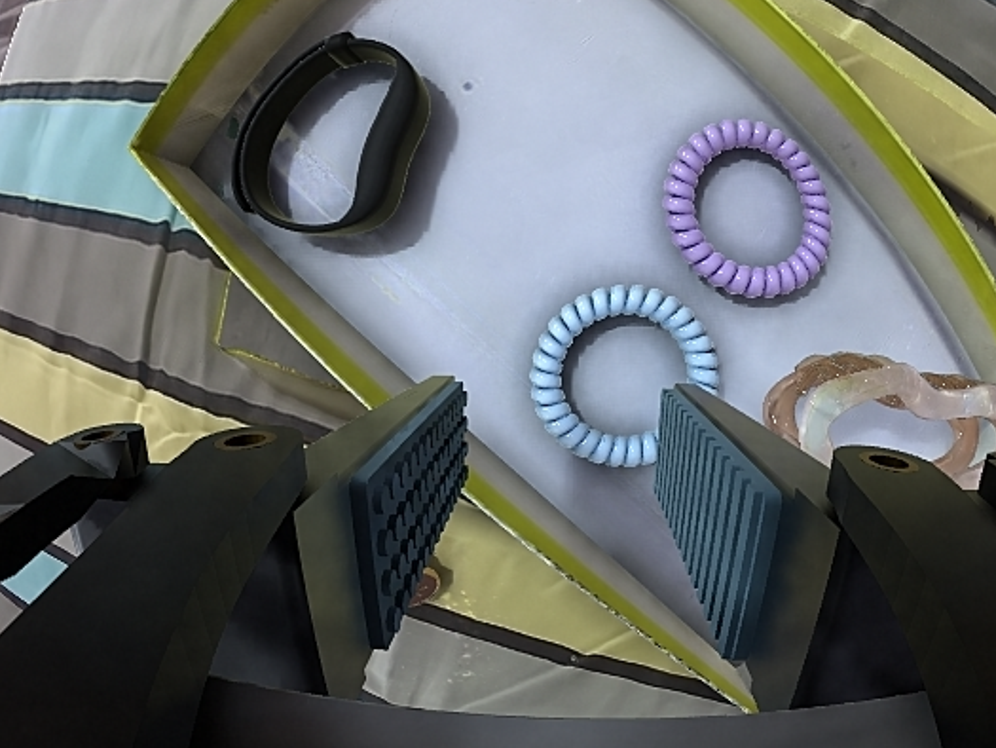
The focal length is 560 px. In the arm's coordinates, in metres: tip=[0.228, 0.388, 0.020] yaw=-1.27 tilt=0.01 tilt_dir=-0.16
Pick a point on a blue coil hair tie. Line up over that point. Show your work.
Blue coil hair tie: at (568, 321)
Spot straight below the gripper: (561, 392)
Error right in the image ≈ 0.001 m
Error up in the image ≈ 0.021 m
Image right, in the arm's axes = (cos(yaw), sin(yaw)) = (cos(-1.27), sin(-1.27)) = (0.296, -0.955)
Image up, in the arm's axes = (-sin(yaw), cos(yaw)) = (0.955, 0.296)
Move = error right × image right + error up × image up = 0.001 × (0.296, -0.955) + 0.021 × (0.955, 0.296) = (0.020, 0.005) m
Target = tip + move = (0.228, 0.388) + (0.020, 0.005) = (0.248, 0.393) m
Length of the move = √(0.020² + 0.005²) = 0.021 m
Already lined up (within 0.02 m)? 0.021 ≥ 0.02, so no
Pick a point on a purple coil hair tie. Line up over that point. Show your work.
Purple coil hair tie: at (693, 247)
Spot straight below the gripper: (561, 392)
Error right in the image ≈ 0.036 m
Error up in the image ≈ 0.044 m
Image right, in the arm's axes = (cos(yaw), sin(yaw)) = (cos(-1.27), sin(-1.27)) = (0.296, -0.955)
Image up, in the arm's axes = (-sin(yaw), cos(yaw)) = (0.955, 0.296)
Move = error right × image right + error up × image up = 0.036 × (0.296, -0.955) + 0.044 × (0.955, 0.296) = (0.053, -0.021) m
Target = tip + move = (0.228, 0.388) + (0.053, -0.021) = (0.281, 0.367) m
Length of the move = √(0.053² + (-0.021)²) = 0.057 m
Already lined up (within 0.02 m)? 0.057 ≥ 0.02, so no
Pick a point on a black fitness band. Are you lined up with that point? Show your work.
Black fitness band: at (389, 130)
Spot straight below the gripper: (561, 392)
Error right in the image ≈ -0.050 m
Error up in the image ≈ 0.075 m
Image right, in the arm's axes = (cos(yaw), sin(yaw)) = (cos(-1.27), sin(-1.27)) = (0.296, -0.955)
Image up, in the arm's axes = (-sin(yaw), cos(yaw)) = (0.955, 0.296)
Move = error right × image right + error up × image up = -0.050 × (0.296, -0.955) + 0.075 × (0.955, 0.296) = (0.057, 0.070) m
Target = tip + move = (0.228, 0.388) + (0.057, 0.070) = (0.285, 0.458) m
Length of the move = √(0.057² + 0.070²) = 0.090 m
Lined up (within 0.02 m)? 0.090 ≥ 0.02, so no
